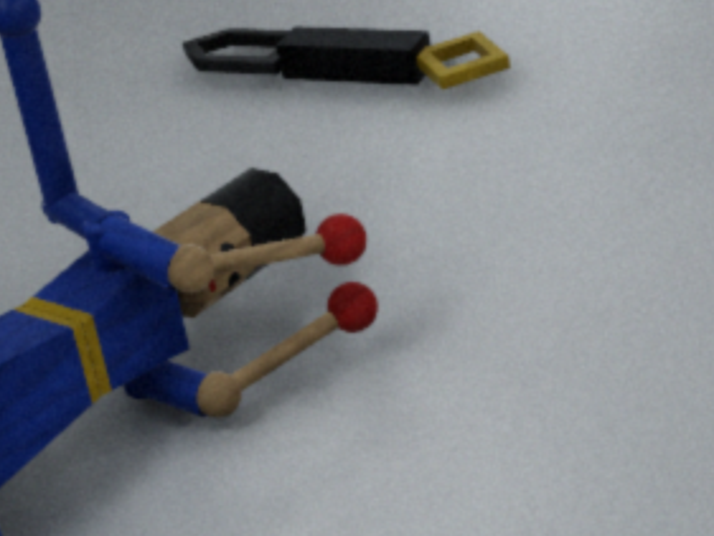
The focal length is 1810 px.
pixel (420, 499)/the link at (293, 57) farther from lens = link at (293, 57)
closer one (the blue drummer at (135, 278), pixel (600, 49)) = blue drummer at (135, 278)
camera-to-pixel (323, 453) distance (cm) = 27
